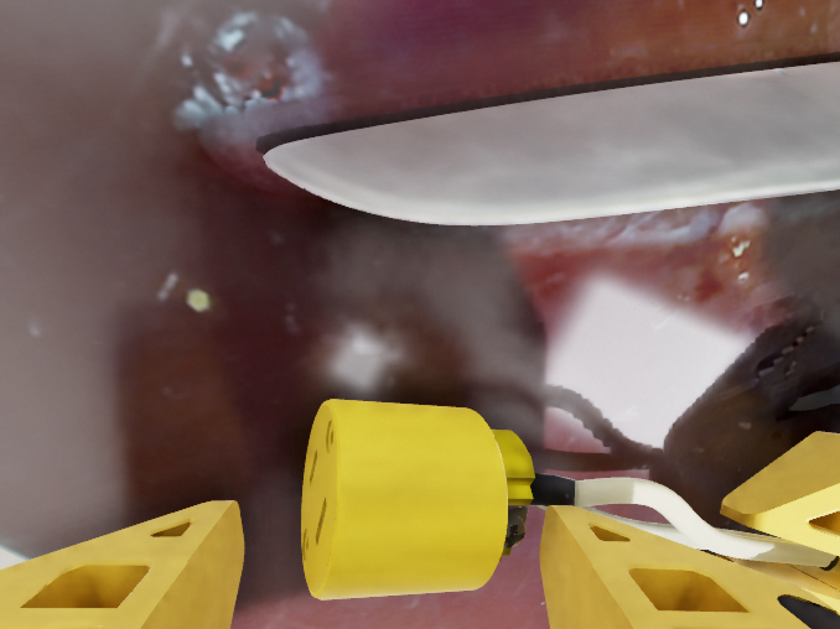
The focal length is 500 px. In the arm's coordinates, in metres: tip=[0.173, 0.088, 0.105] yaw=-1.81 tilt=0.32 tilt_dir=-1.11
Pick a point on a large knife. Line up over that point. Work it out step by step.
Large knife: pixel (546, 150)
Going straight down, the gripper lands at: (376, 476)
Gap right in the picture ~ 0.026 m
Gap up in the picture ~ 0.065 m
Picture right, in the arm's axes = (cos(yaw), sin(yaw)) = (cos(-1.81), sin(-1.81)) = (-0.237, -0.972)
Picture up, in the arm's axes = (-sin(yaw), cos(yaw)) = (0.972, -0.237)
Move = gap right * picture right + gap up * picture up = 0.026 * (-0.237, -0.972) + 0.065 * (0.972, -0.237) = (0.057, -0.041) m
New position = tip + move = (0.173, 0.088) + (0.057, -0.041) = (0.230, 0.047) m
Distance to move = sqrt(0.057**2 + (-0.041)**2) = 0.070 m
Already lined up (within 0.02 m)? 0.070 >= 0.02, so no
